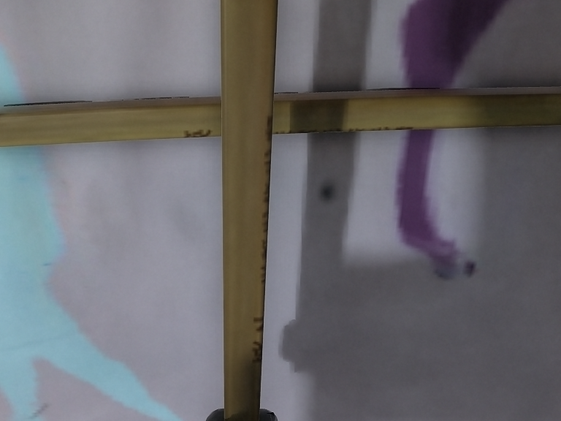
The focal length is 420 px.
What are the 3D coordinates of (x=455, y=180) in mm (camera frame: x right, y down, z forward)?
(40, -7, 97)

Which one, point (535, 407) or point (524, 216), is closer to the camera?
point (524, 216)

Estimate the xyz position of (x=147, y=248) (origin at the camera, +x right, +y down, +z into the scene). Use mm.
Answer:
(-32, 9, 103)

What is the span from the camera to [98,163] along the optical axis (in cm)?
9.1

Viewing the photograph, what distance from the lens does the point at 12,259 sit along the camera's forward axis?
0.328 ft

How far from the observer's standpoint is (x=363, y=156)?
96 millimetres

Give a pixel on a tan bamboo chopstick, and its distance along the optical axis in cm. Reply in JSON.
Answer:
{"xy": [241, 131], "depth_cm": 5.7}

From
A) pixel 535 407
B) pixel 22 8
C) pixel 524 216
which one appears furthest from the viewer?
pixel 535 407

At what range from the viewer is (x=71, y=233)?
10.1 cm

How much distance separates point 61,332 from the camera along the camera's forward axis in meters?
0.111

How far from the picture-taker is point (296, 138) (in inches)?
3.60

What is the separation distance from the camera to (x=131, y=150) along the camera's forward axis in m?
0.090

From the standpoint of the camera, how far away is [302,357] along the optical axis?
4.85 inches

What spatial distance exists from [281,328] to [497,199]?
0.064 meters

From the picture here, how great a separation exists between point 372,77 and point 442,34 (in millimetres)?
15

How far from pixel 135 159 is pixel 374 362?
90mm

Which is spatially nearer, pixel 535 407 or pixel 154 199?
pixel 154 199

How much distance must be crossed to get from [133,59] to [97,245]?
4.5 cm
